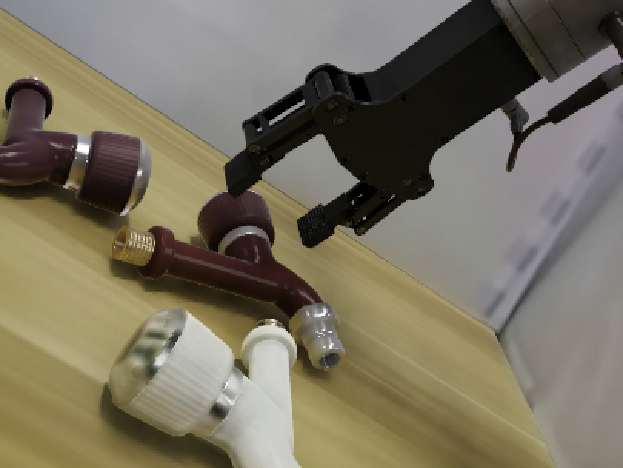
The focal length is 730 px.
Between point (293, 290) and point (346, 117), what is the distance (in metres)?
0.093

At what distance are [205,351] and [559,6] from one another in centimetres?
19.9

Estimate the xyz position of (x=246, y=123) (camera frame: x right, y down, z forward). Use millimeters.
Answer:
(-31, -53, 353)

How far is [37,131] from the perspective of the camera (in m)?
0.341

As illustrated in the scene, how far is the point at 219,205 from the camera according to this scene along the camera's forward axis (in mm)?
386

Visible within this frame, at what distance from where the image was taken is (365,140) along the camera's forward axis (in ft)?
1.149

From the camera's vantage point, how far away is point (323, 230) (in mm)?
398

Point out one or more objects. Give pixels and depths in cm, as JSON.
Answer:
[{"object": "brown faucet", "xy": [256, 274], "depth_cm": 35.9}, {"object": "white faucet", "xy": [169, 368], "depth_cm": 23.5}]

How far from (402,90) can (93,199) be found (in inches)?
6.10

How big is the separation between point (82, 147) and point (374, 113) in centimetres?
13.8

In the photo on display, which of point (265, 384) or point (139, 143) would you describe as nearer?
point (265, 384)

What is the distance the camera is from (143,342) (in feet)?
0.784

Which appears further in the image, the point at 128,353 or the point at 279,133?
the point at 279,133

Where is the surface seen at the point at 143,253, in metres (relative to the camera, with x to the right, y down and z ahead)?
(-0.074, 0.009, 0.323)

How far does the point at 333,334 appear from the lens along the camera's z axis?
1.182 ft

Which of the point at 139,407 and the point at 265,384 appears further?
the point at 265,384

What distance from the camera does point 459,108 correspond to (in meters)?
0.346

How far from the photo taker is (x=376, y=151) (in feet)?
1.171
